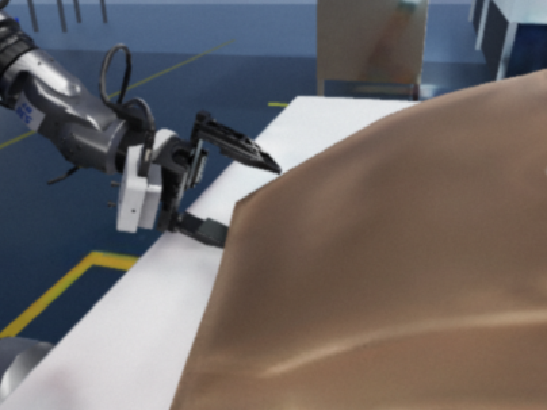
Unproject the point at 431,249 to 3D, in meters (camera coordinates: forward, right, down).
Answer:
(0.310, 0.095, 0.027)

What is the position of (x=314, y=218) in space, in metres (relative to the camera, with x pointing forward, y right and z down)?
(0.405, 0.033, 0.011)

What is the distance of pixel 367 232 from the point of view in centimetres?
35.1

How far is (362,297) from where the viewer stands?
28.9 cm

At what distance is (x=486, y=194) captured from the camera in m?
0.35

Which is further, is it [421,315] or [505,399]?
[421,315]

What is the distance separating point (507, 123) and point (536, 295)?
207mm

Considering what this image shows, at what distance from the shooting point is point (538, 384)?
8.13 inches

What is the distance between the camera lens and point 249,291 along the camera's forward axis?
1.127ft

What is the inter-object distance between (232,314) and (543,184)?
0.22m

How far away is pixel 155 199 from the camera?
1.282ft

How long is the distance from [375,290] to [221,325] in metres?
0.10

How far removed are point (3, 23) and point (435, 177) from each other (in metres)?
0.39

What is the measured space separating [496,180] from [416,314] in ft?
0.47

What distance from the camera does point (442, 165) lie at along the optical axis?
39.7 cm

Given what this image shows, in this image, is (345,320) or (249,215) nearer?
(345,320)

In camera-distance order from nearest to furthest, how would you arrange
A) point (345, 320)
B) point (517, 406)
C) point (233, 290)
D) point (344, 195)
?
point (517, 406), point (345, 320), point (233, 290), point (344, 195)

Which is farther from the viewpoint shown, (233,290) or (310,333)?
(233,290)

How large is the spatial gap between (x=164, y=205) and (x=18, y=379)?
18.8 cm

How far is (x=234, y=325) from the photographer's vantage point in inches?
12.24

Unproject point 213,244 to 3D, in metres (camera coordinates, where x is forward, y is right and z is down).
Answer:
(0.468, -0.056, 0.036)

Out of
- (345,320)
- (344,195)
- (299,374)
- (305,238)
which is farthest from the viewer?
(344,195)

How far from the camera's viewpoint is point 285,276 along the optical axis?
0.34 m
